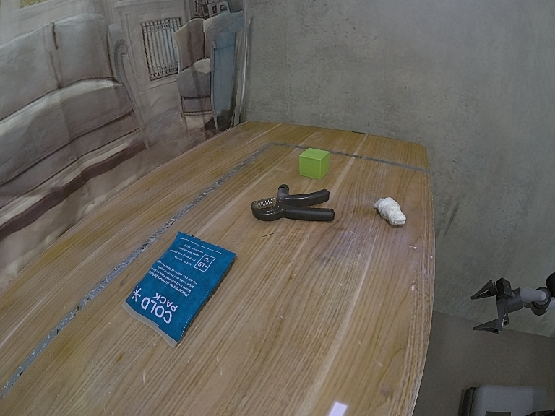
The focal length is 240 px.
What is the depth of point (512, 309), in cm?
35.5
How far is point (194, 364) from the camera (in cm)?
22.8
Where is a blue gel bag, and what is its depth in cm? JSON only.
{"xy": [168, 284], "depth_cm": 30.5}
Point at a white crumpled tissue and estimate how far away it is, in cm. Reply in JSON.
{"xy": [386, 209], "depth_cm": 40.3}
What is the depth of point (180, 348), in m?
0.244
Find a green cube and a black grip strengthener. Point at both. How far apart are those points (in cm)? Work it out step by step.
Green cube: at (312, 166), depth ≈ 53.8 cm
Black grip strengthener: at (287, 208), depth ≈ 42.9 cm
Offset across the image ≈ 11.3 cm
Depth offset = 53.8 − 42.9 = 10.9 cm
Straight-line distance = √(offset across the image² + depth offset²) = √(11.3² + 10.9²) = 15.7 cm
